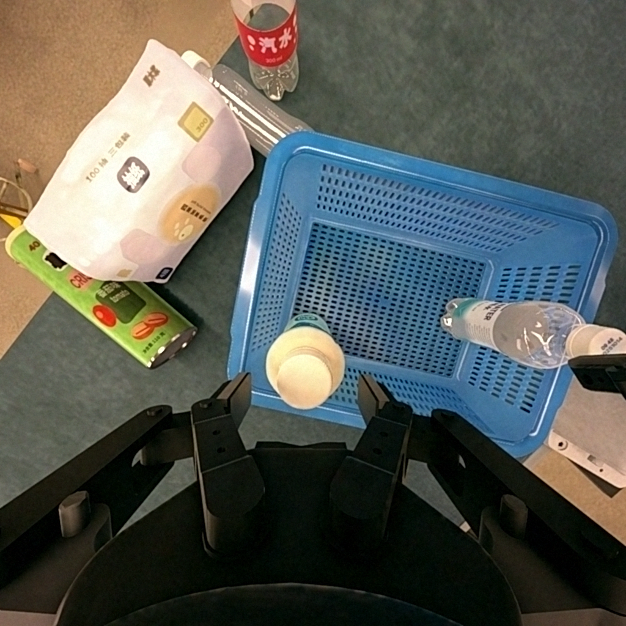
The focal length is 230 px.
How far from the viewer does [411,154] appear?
0.302 m

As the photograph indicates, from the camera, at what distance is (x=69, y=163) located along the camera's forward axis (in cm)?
19.4

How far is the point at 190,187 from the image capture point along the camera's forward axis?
22.5 cm

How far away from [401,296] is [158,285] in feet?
1.120

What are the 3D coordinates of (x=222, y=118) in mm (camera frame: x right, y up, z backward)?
(-81, 174, -204)

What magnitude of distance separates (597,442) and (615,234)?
0.254 meters

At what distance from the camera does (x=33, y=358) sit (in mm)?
326

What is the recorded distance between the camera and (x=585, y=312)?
0.227 metres

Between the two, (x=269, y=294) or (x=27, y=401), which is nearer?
(x=269, y=294)

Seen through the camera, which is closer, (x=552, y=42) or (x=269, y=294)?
(x=269, y=294)

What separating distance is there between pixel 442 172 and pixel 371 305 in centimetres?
16.7

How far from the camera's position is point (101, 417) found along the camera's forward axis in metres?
0.338

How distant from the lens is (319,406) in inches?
9.19

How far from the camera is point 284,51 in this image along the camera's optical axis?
0.230m

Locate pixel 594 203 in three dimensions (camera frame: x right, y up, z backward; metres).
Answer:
(0.266, 0.103, -0.215)

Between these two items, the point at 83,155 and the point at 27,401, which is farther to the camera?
the point at 27,401

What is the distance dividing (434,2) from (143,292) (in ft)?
1.656
